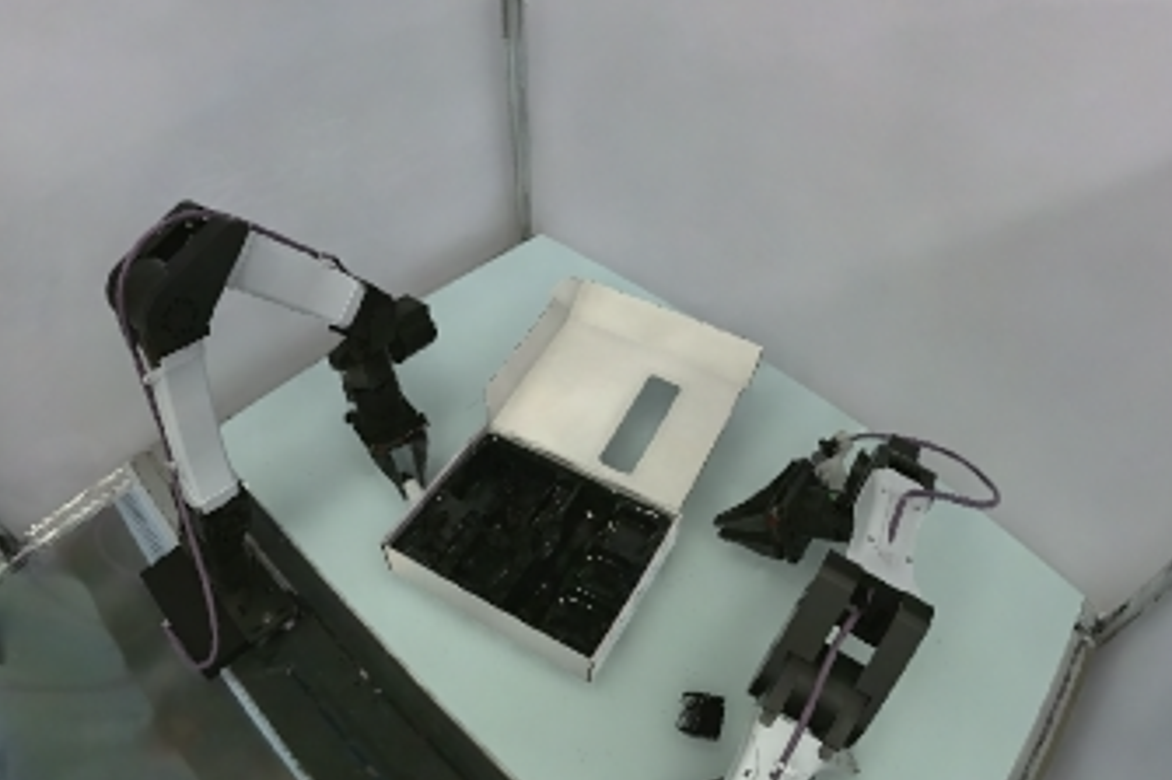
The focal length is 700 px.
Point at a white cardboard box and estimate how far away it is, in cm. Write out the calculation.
Pixel: (652, 428)
Endpoints: (487, 407), (681, 521)
Size in pixels = √((681 − 487)² + (521 − 407)²) = 225 px
True size ≈ 27.6 cm
Distance from the camera = focal length × true size / size in pixels = 700 × 27.6 / 225 = 85.9 cm
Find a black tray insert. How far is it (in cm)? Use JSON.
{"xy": [582, 599], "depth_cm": 74.1}
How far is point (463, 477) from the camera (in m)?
0.844
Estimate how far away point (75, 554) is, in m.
0.855
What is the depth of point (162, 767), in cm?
67.8
